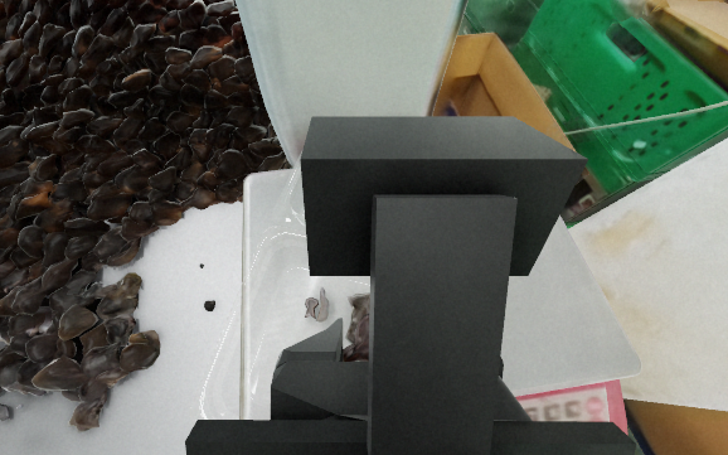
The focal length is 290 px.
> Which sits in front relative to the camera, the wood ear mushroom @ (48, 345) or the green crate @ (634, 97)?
The wood ear mushroom sits closer.
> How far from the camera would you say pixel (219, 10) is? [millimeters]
Somewhere near 398 mm.
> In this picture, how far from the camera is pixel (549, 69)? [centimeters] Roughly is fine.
That's 94 cm.
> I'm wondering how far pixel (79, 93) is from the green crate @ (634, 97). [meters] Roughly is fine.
~1.10 m
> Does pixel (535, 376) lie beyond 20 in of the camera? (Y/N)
N
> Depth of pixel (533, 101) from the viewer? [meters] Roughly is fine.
0.97 m from the camera.
